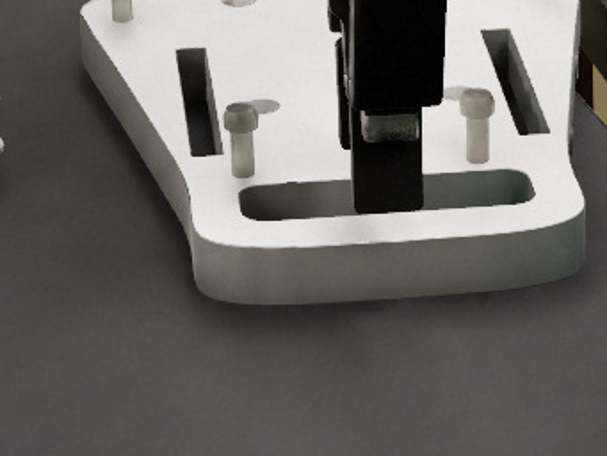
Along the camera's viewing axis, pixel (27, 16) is one thousand two hundred forty-eight millimetres out.
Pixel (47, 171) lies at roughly one thousand one hundred eighteen millimetres from the camera.
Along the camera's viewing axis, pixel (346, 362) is nine hundred eighty-six millimetres out.
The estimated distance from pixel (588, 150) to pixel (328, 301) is one hundred forty-five millimetres.
